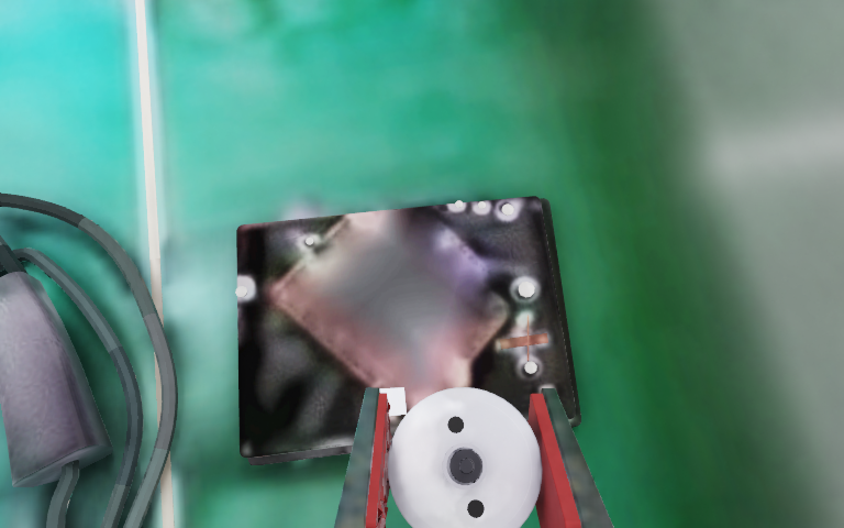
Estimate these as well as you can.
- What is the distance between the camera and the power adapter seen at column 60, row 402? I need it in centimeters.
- The power adapter seen at column 60, row 402 has a depth from the camera of 23.3 cm.
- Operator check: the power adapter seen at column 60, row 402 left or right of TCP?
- From the hand's current position, the power adapter seen at column 60, row 402 is to the left.
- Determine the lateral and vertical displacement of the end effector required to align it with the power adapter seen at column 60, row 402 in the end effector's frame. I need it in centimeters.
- The alignment correction needed for the power adapter seen at column 60, row 402 in the gripper frame is 14.8 cm to the left and 3.9 cm down.
